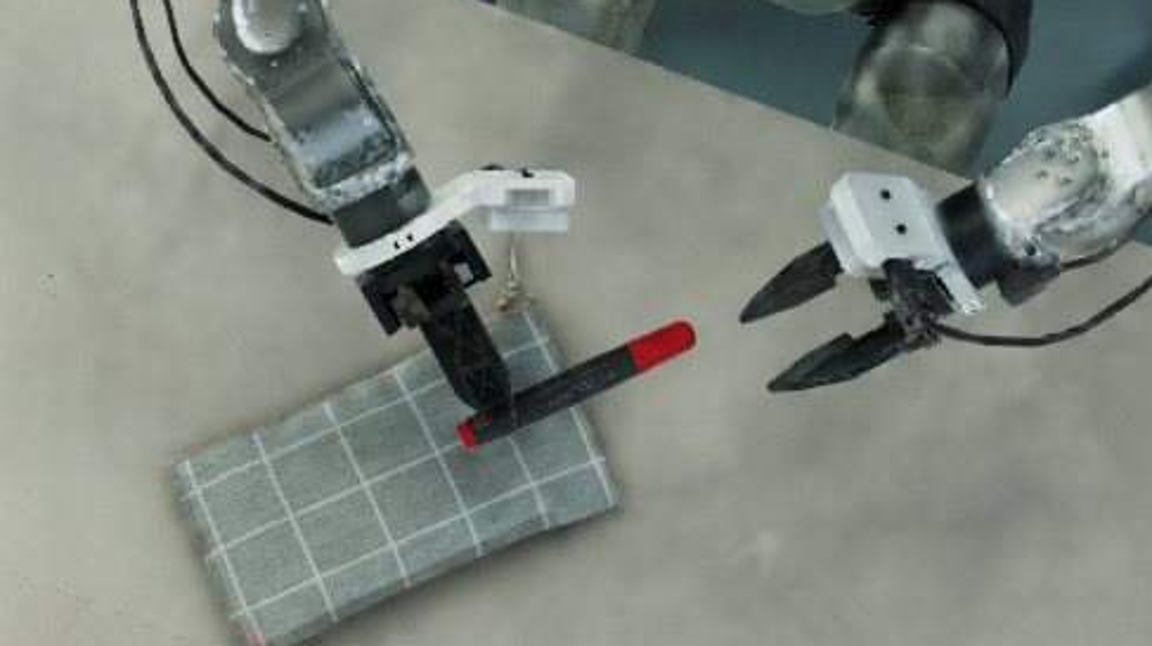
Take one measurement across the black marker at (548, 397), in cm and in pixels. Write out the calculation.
Real size ≈ 9.6 cm
Opposite edges: (461, 438), (633, 358)
Size in the image = sqrt((633 - 461)^2 + (438 - 358)^2) = 190 px
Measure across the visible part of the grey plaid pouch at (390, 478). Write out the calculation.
Real size ≈ 11.3 cm
Opposite edges: (352, 385), (432, 577)
Size in the image = sqrt((432 - 352)^2 + (577 - 385)^2) = 208 px
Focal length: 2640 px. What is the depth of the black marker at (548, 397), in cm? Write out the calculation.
Distance = focal length * real size / size in the image = 2640 * 9.6 / 190 = 133.4 cm
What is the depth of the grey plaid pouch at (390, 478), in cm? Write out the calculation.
Distance = focal length * real size / size in the image = 2640 * 11.3 / 208 = 143.4 cm
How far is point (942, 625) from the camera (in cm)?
141.1
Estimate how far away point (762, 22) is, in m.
2.35
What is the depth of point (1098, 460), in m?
1.44
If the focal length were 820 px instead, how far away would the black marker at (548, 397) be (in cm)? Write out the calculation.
Distance = focal length * real size / size in the image = 820 * 9.6 / 190 = 41.4 cm
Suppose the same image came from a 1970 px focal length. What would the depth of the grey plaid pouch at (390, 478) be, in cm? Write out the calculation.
Distance = focal length * real size / size in the image = 1970 * 11.3 / 208 = 107.0 cm
